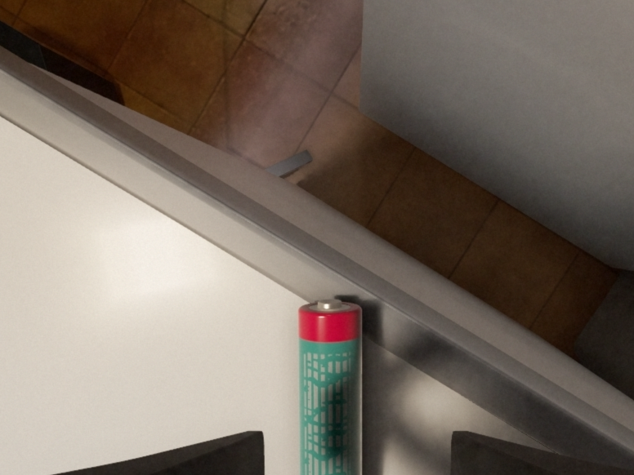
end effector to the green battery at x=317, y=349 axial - 2 cm
